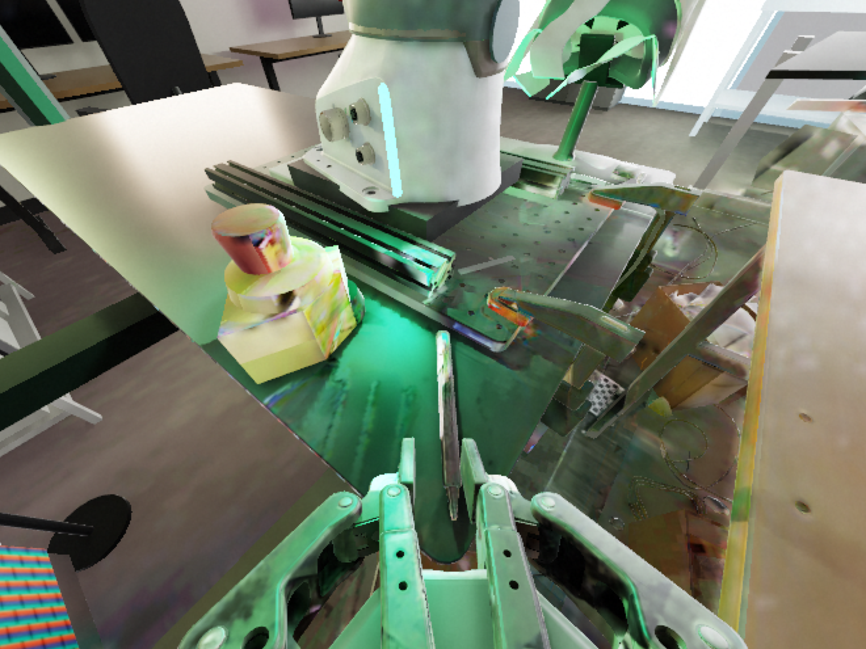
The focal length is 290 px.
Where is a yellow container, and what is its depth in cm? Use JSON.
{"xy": [312, 307], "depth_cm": 19.2}
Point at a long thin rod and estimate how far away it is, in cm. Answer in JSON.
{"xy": [453, 476], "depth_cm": 16.2}
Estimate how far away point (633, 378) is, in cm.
125.6
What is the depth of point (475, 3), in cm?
18.2
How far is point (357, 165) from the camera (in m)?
0.290
